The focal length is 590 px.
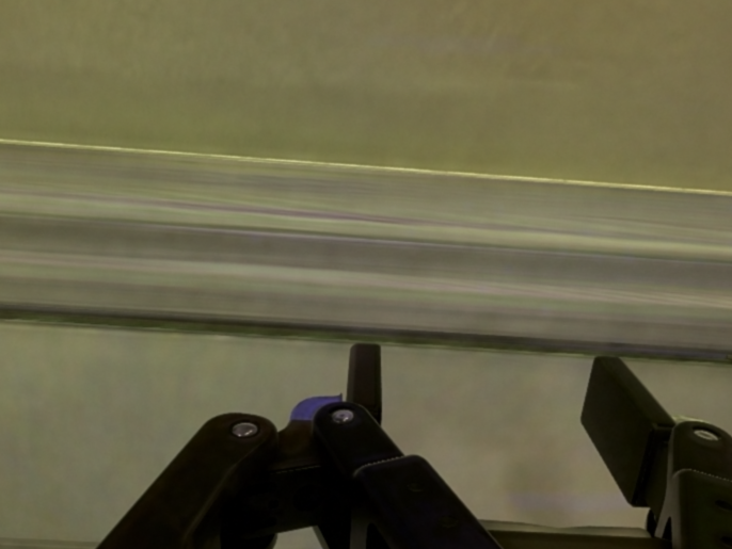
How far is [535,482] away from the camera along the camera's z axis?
261 millimetres

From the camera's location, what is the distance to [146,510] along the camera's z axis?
8.6 cm

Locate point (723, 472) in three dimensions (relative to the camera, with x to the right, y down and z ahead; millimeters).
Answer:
(64, 36, 101)

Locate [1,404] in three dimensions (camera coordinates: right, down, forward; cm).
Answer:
(-15.8, 5.7, 25.9)

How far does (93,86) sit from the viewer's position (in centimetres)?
23.9

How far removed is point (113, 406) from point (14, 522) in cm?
7.4

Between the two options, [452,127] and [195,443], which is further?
[452,127]

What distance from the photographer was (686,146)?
23.9cm

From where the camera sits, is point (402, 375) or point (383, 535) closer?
point (383, 535)

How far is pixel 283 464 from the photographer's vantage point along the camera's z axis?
4.24 inches

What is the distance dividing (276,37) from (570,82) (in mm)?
115

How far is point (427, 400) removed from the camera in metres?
0.256

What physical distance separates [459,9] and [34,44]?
0.162 meters

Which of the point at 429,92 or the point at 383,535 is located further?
the point at 429,92

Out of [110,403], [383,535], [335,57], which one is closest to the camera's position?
[383,535]

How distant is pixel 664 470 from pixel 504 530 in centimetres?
5.0

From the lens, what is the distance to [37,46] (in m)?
0.237

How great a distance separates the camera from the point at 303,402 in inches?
5.12

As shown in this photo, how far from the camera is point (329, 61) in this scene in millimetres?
236

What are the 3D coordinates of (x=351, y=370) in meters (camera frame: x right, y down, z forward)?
(-0.003, 0.023, 0.141)

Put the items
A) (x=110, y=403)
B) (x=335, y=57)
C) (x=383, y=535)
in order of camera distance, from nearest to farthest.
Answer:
(x=383, y=535)
(x=335, y=57)
(x=110, y=403)

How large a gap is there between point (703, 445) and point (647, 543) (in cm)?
3.3

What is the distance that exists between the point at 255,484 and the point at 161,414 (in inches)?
6.68
